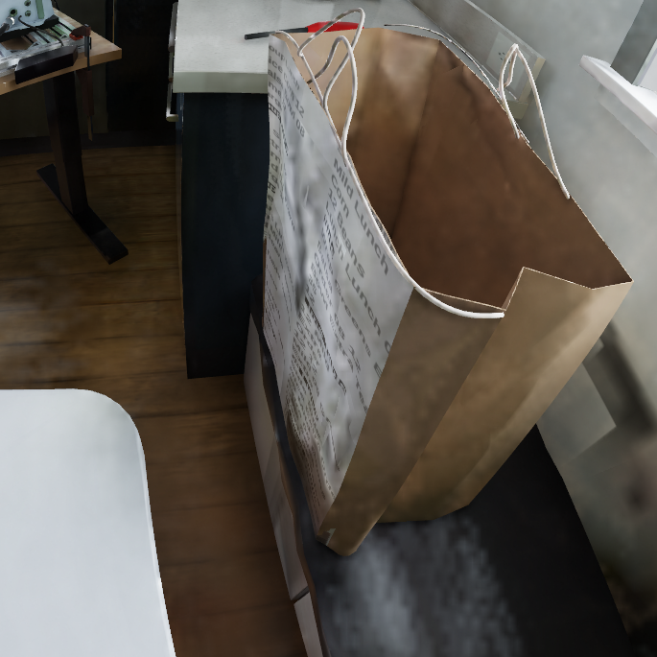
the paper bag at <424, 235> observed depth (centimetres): 74.4
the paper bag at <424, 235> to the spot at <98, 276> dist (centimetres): 119.8
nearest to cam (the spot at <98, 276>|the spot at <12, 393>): spot at <12, 393>
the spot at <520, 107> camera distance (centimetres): 85.0
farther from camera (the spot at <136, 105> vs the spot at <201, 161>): spot at <136, 105>
